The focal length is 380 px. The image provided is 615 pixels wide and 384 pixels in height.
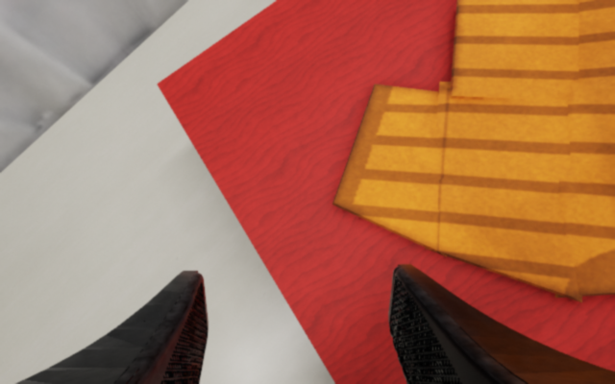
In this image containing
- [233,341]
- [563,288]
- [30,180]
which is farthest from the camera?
[30,180]

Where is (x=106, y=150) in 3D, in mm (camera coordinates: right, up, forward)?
(-234, 49, 446)

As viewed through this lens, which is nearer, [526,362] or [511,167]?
[526,362]

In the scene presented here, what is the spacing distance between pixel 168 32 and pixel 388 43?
11.97 inches

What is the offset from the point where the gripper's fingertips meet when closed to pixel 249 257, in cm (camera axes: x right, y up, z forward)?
(-5.5, -3.3, 25.9)

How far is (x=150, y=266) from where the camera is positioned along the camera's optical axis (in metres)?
0.398

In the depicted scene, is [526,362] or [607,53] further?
[607,53]

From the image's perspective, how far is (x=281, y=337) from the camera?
35.4 centimetres

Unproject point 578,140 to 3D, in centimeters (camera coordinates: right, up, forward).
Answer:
(17.3, 3.3, 24.4)

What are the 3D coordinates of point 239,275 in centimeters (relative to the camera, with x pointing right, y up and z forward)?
(-6.7, -8.2, 37.7)

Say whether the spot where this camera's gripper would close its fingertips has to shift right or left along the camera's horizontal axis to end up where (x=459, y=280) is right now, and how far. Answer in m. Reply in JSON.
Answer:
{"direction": "right", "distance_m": 0.100}

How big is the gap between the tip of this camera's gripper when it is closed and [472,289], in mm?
165

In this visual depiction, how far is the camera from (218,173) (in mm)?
299

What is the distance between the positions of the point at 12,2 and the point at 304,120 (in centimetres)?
30.6

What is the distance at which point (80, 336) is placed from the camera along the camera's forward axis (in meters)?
0.392

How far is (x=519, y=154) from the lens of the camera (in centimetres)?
25.2

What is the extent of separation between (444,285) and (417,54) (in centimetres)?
17.2

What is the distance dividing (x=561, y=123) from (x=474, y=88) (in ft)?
0.193

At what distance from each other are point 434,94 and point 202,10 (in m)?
0.334

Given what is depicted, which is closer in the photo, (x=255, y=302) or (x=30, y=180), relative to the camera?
(x=255, y=302)

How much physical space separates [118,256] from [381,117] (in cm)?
31.1

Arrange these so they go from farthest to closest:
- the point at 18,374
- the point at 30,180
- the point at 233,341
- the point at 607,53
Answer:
1. the point at 30,180
2. the point at 18,374
3. the point at 233,341
4. the point at 607,53

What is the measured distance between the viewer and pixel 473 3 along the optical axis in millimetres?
281

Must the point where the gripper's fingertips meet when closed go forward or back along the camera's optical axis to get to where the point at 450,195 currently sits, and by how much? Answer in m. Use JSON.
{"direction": "forward", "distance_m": 0.135}

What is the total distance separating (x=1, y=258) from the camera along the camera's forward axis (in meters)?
0.435

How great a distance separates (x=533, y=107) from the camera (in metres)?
0.255

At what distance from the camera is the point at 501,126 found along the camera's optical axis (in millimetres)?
258
